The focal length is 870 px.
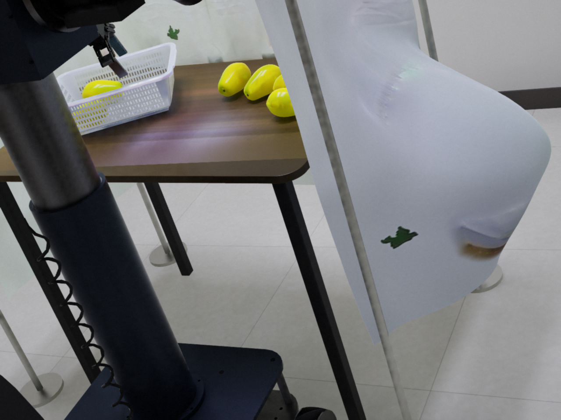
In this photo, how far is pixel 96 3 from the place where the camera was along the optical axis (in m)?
1.392

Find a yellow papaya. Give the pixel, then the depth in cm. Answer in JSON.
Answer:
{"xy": [229, 78], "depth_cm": 215.1}

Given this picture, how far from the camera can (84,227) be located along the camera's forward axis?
1.668 m

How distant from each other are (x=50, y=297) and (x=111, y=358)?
64.7 centimetres

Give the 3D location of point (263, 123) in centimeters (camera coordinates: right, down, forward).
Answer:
(-4.0, -19.8, 199.5)

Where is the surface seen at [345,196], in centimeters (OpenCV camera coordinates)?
(12.2, -2.5, 163.6)

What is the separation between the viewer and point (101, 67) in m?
2.373

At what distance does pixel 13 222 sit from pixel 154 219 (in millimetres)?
776

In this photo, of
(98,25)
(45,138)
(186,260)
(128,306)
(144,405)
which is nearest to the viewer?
(45,138)

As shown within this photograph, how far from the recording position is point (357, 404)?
210.6cm

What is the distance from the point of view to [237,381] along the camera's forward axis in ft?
6.499

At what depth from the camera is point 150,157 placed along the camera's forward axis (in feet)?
6.584

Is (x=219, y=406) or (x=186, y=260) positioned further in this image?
(x=186, y=260)

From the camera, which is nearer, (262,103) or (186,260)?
(262,103)

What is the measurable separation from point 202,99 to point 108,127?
0.252 m

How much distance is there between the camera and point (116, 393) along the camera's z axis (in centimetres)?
206.5

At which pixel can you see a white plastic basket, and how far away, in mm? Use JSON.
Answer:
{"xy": [145, 96], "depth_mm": 2182}

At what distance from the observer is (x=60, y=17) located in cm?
140.9

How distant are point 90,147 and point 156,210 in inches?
26.97
